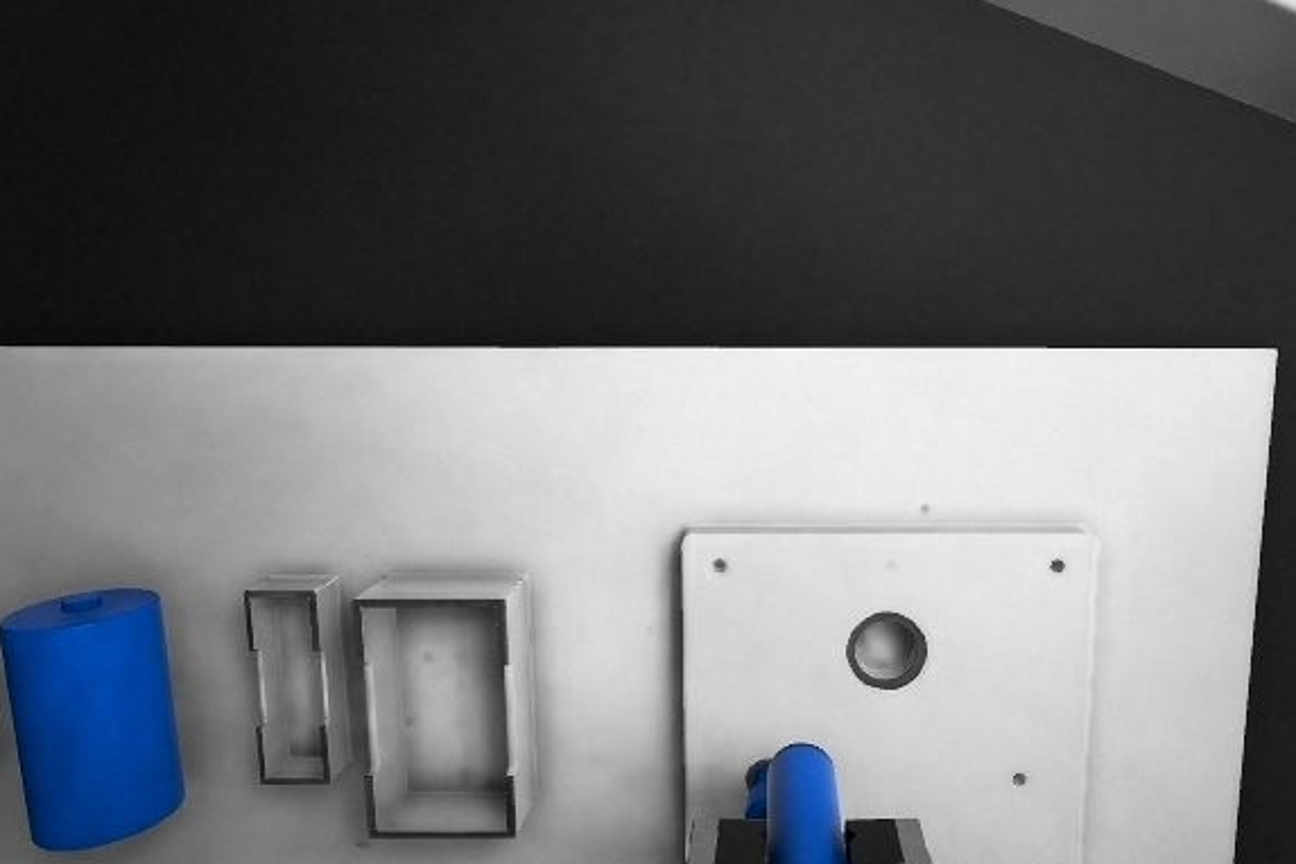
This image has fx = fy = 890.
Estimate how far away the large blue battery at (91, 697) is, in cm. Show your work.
Real size ≈ 6.3 cm
Opposite edges: (76, 595), (114, 841)
Size in the image = √((114 - 76)² + (841 - 595)²) = 249 px
Depth = focal length × real size / size in the image = 890 × 6.3 / 249 = 22.5 cm
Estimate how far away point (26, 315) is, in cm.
24.1
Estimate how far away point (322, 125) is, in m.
0.234
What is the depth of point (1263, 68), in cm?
68.4
